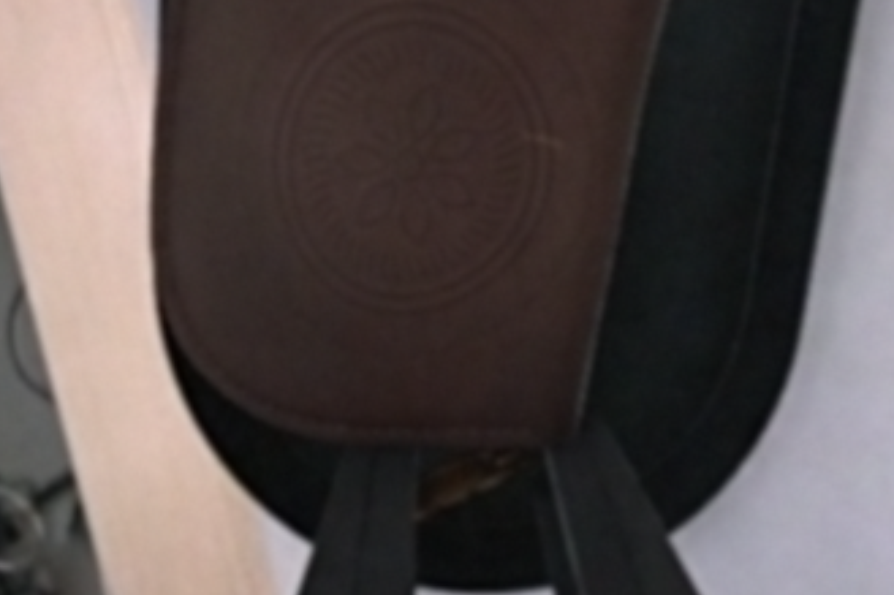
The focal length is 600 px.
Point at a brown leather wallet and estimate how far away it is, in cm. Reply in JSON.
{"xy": [419, 120], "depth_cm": 9.9}
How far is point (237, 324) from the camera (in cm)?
10.9
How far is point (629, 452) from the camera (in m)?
0.17
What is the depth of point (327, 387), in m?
0.11
